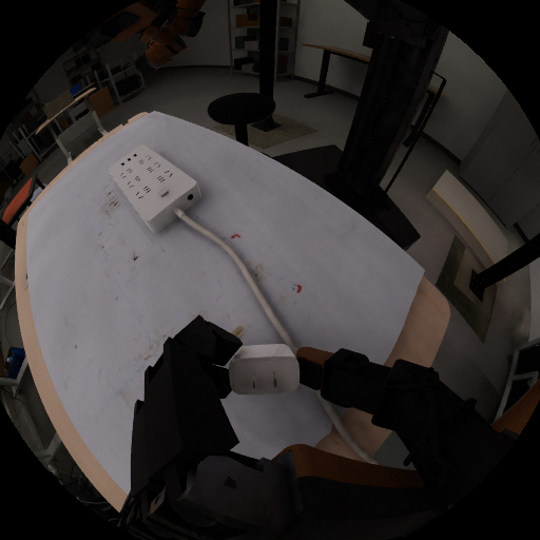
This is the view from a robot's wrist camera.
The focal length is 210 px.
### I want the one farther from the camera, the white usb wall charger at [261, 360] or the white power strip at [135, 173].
The white power strip.

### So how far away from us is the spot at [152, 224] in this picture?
22.5 cm.

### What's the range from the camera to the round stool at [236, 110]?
63.8 cm.

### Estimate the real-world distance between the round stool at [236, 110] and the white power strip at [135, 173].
61.7 cm.

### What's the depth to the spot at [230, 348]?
13.5 cm.

